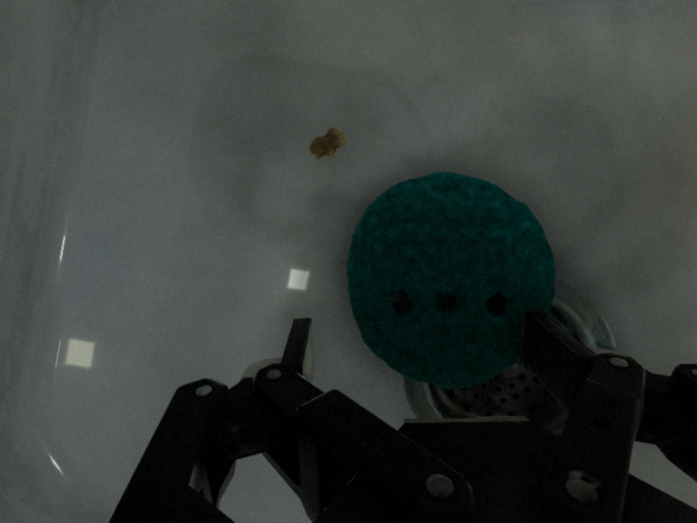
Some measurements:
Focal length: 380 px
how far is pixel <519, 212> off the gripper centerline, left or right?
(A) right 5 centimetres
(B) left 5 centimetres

(A) right 5 centimetres

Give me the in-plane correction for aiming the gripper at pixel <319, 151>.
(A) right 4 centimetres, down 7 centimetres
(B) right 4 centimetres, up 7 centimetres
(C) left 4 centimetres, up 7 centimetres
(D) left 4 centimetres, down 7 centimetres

(C) left 4 centimetres, up 7 centimetres

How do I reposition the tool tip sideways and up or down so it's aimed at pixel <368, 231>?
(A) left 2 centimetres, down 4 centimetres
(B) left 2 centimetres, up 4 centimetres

(B) left 2 centimetres, up 4 centimetres

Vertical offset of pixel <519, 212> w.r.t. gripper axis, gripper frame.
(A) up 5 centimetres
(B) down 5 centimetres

(A) up 5 centimetres

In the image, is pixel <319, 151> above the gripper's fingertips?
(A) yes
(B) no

(A) yes

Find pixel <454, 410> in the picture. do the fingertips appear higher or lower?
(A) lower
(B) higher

(B) higher

